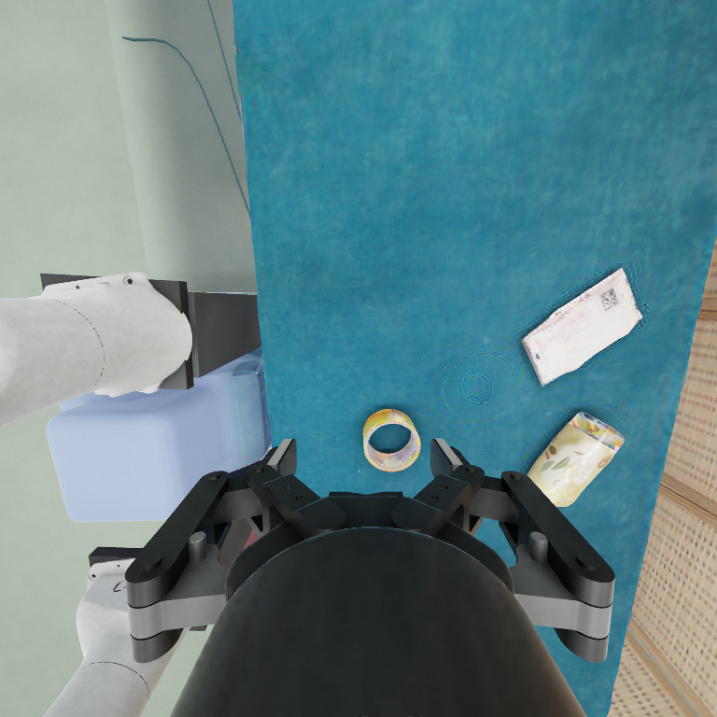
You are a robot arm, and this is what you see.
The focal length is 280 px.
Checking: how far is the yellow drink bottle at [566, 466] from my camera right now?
about 45.2cm

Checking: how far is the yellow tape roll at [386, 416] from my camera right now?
about 45.2cm

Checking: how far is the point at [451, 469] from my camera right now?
about 14.2cm

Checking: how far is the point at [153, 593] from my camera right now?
about 7.6cm

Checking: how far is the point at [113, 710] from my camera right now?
about 36.2cm

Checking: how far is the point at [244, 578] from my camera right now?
about 7.7cm

